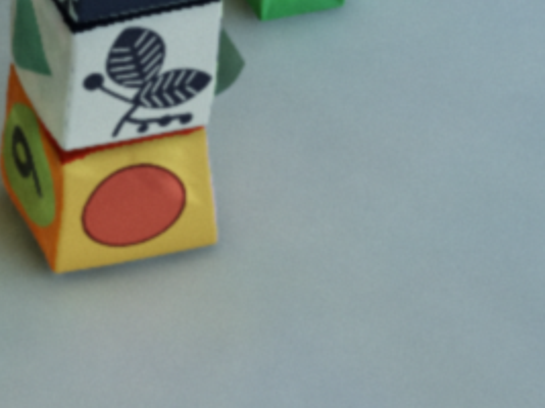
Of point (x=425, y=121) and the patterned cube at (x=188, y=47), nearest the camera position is the patterned cube at (x=188, y=47).
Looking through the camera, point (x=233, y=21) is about 127.3 centimeters away.
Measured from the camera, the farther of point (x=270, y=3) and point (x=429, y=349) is point (x=270, y=3).
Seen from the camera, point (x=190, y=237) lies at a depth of 112.3 centimeters.
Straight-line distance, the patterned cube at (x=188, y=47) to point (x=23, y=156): 11.9 centimeters.
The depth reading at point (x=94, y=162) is 106.2 centimeters.
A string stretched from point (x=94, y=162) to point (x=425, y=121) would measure 23.6 centimeters.
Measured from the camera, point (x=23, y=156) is 110.2 centimeters away.
